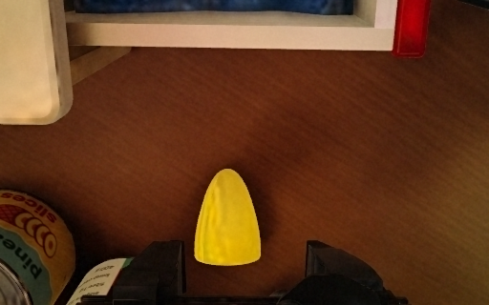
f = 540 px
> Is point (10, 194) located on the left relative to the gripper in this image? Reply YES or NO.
YES.
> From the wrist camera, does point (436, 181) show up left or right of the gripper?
right
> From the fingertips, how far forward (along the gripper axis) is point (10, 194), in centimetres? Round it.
6
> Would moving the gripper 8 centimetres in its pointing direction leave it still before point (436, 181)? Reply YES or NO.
NO.
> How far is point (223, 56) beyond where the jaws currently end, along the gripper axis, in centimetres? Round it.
4
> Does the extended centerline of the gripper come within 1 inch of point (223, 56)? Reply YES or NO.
NO.
